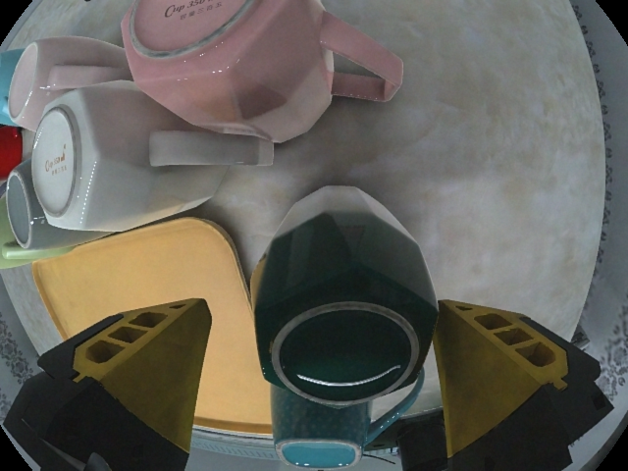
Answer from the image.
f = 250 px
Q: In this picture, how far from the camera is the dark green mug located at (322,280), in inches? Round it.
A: 3
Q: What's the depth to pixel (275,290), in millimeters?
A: 72
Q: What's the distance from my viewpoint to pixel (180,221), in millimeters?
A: 162
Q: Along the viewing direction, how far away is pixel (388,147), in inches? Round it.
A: 6
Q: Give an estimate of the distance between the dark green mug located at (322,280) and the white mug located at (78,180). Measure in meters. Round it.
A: 0.09
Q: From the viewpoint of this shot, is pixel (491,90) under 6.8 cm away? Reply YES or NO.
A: NO
